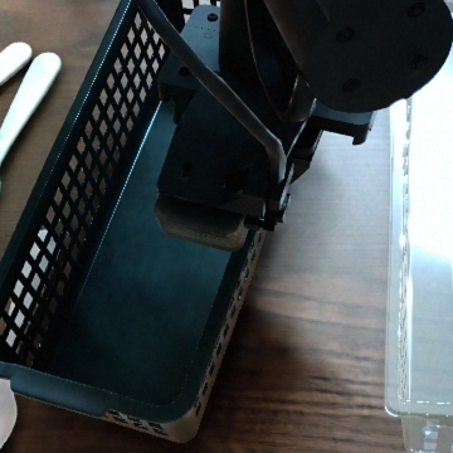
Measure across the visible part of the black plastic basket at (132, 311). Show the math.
Real size ≈ 13.5 cm
Edge pixels: (36, 179), (251, 277)
Apparent size = √((251 − 36)² + (277 − 179)²) = 236 px
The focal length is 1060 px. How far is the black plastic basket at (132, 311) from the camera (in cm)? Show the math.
Distance = focal length × real size / apparent size = 1060 × 13.5 / 236 = 60.6 cm
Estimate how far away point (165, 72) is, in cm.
51.2
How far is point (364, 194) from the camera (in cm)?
66.0
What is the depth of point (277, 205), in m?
0.444
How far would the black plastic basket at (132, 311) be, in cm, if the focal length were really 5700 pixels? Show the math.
Distance = focal length × real size / apparent size = 5700 × 13.5 / 236 = 326.1 cm
